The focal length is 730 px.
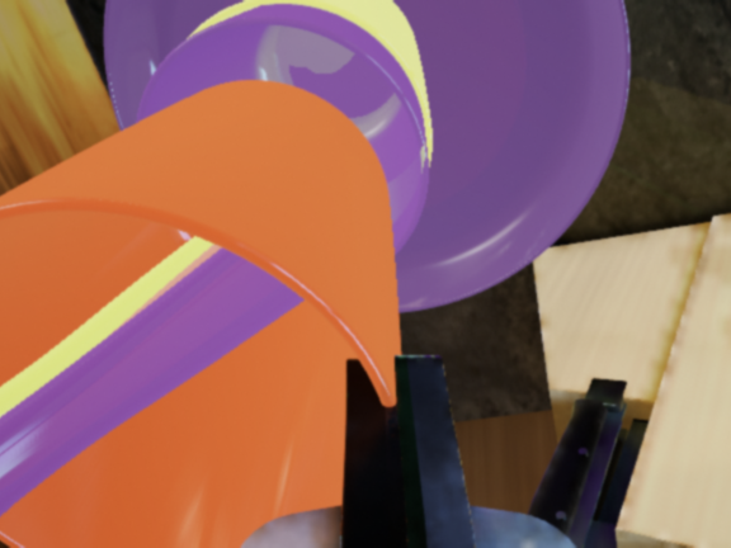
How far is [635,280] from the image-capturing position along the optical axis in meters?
0.33

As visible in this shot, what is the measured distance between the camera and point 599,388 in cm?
27.6

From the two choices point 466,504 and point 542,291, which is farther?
point 542,291

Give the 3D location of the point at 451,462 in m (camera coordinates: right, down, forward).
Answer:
(0.010, 0.022, 0.086)

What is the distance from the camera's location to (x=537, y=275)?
354mm

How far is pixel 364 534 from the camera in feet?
0.25

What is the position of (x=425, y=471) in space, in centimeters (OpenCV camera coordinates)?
(0.7, 2.3, 8.5)

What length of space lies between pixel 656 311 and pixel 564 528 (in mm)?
118

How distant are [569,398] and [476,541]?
213 mm

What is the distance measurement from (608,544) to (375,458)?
0.17 meters

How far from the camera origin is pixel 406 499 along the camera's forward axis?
0.08m

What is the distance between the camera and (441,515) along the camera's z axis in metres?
0.08

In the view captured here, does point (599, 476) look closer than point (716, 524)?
No

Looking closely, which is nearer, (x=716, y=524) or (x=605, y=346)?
(x=716, y=524)

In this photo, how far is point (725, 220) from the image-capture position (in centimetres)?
35.0

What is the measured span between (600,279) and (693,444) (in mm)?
112

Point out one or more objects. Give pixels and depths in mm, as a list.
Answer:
- knife (589, 435): 258 mm
- purple utensil (109, 393): 115 mm

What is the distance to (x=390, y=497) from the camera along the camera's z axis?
0.08m
